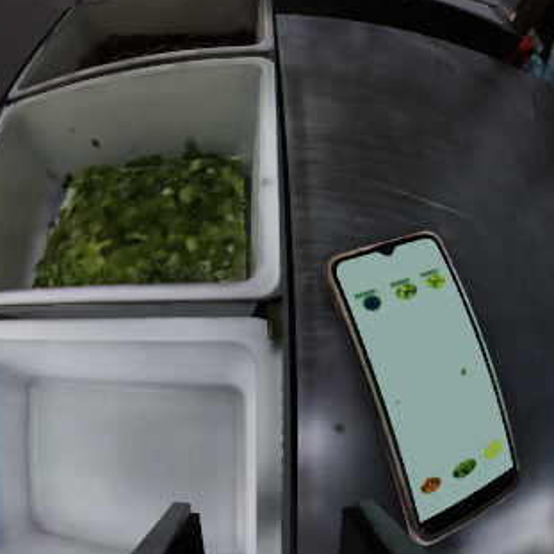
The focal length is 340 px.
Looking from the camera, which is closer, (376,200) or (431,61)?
(376,200)

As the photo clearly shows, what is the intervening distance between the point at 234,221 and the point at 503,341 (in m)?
0.173

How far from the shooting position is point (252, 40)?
20.4 centimetres

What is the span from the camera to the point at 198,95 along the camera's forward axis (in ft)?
0.440

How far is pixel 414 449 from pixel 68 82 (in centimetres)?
24.3

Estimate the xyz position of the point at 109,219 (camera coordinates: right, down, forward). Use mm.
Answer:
(-75, -28, 140)

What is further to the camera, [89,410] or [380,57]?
[380,57]

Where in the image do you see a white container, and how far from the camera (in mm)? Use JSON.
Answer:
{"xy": [223, 11], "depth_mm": 182}

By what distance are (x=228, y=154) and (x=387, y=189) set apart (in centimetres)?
10.3

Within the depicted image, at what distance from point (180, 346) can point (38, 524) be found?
14.0 cm

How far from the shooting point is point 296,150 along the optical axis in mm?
214

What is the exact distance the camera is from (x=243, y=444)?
0.127 metres

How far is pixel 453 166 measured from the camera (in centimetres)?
22.1

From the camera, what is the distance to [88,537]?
0.349 ft

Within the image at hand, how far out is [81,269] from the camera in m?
0.130

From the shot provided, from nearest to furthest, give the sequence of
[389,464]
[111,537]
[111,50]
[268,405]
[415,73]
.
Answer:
[268,405] → [111,537] → [389,464] → [111,50] → [415,73]

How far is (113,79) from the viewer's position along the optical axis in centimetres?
12.0

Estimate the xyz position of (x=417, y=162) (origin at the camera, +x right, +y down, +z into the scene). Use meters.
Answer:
(0.099, -0.083, 0.218)

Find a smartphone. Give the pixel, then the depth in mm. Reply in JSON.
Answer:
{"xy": [383, 310], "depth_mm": 167}
